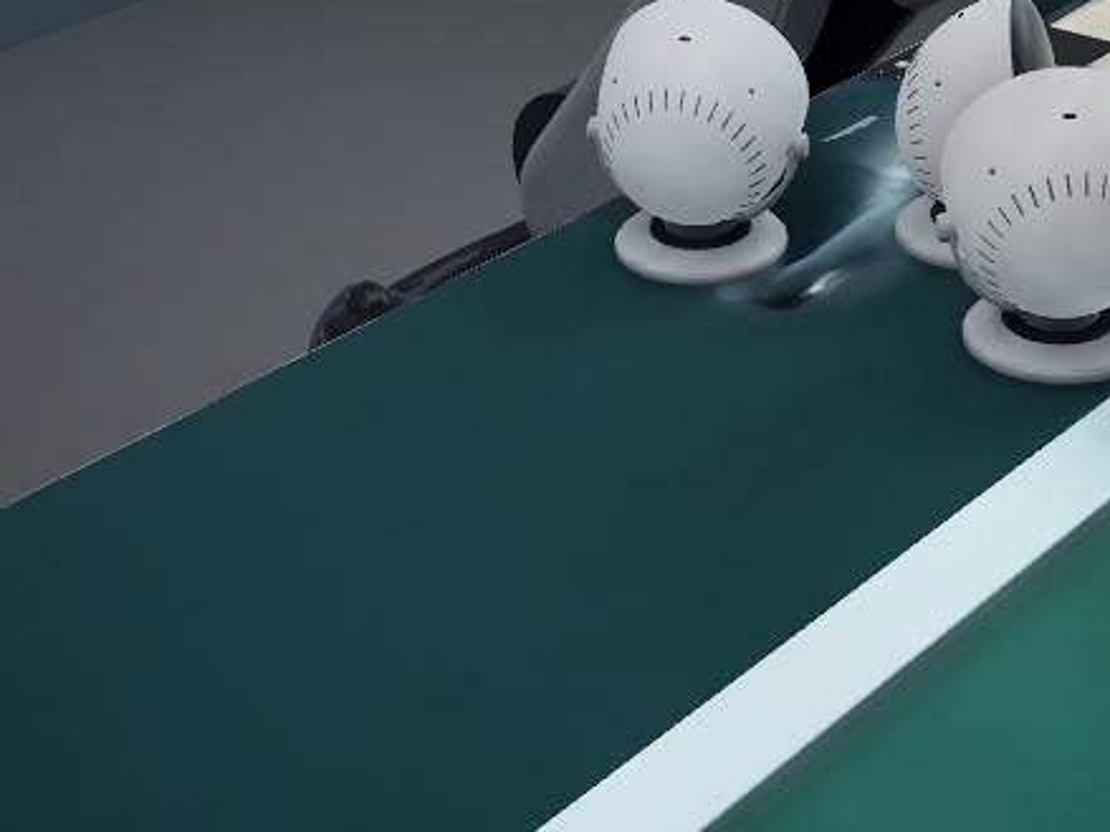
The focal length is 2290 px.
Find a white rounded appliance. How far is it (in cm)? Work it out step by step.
Location: (1065, 147)
Edge pixels: (1061, 68), (1061, 384)
Span in the image = 384 - 68 = 316 px
Physical span: about 15.6 cm
Distance from the camera = focal length * physical span / span in the image = 2290 * 15.6 / 316 = 113.1 cm
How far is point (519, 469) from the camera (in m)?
1.09
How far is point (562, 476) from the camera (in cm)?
108.4
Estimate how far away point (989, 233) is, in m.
1.12
